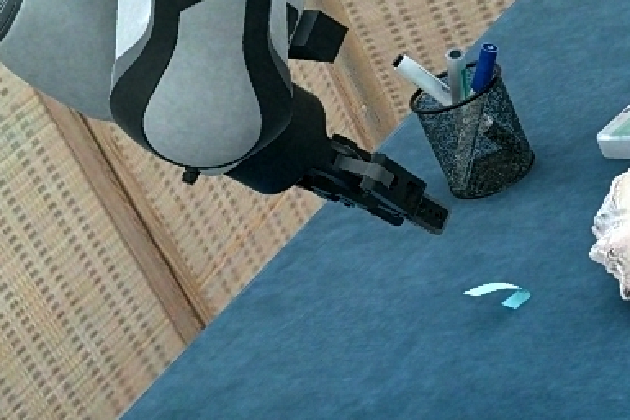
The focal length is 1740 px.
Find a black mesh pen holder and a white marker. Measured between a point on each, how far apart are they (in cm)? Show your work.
Black mesh pen holder: at (493, 167), depth ≈ 160.6 cm
White marker: at (432, 90), depth ≈ 156.8 cm
Offset in the image plane ≈ 8.7 cm
Depth offset = 160.6 − 156.8 = 3.8 cm
Straight-line distance = √(offset in the image plane² + depth offset²) = √(8.7² + 3.8²) = 9.5 cm
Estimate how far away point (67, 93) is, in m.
1.037
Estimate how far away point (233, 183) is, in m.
2.128
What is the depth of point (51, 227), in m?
1.870
